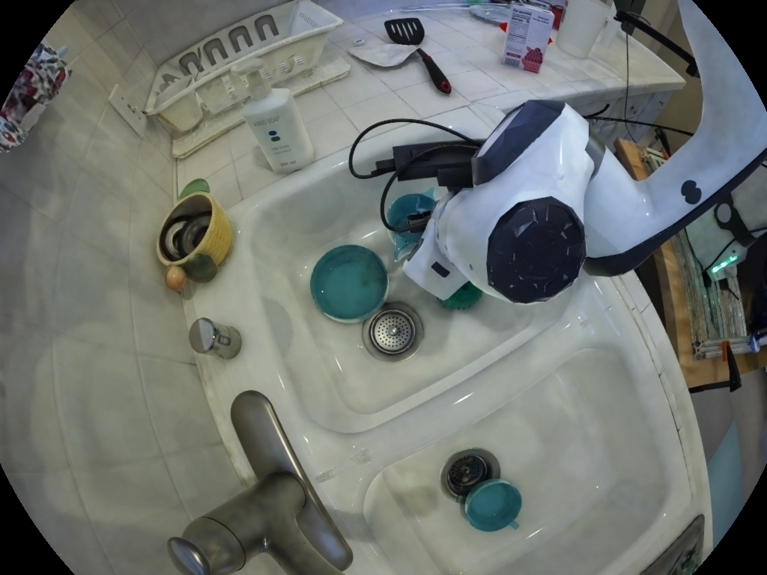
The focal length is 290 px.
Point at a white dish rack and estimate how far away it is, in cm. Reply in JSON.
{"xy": [301, 44], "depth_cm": 42.3}
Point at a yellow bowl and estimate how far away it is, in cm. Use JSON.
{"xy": [210, 254], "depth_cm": 34.0}
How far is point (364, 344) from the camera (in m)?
0.535
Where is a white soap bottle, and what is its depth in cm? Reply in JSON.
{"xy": [285, 137], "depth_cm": 35.8}
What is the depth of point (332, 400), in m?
0.434
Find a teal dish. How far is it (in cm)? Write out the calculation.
Pixel: (365, 285)
Endpoints: (310, 283), (388, 283)
Span in pixels = 388 - 310 = 78 px
Real span: about 15.0 cm
Depth = focal length * real span / span in pixels = 290 * 15.0 / 78 = 55.8 cm
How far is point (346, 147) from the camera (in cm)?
43.7
